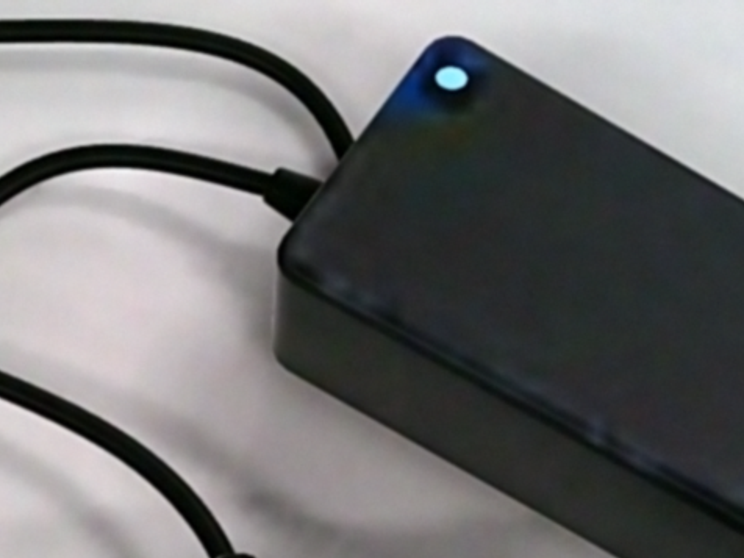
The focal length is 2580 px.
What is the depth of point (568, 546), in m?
0.37
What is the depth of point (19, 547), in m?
0.37
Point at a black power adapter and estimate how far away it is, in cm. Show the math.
Pixel: (563, 257)
Opposite edges: (483, 482), (672, 157)
Apparent span = sqrt((672 - 483)^2 + (482 - 157)^2) = 376 px
Actual span ≈ 5.3 cm
Depth = focal length * actual span / apparent span = 2580 * 5.3 / 376 = 36.4 cm
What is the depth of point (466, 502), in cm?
37.4
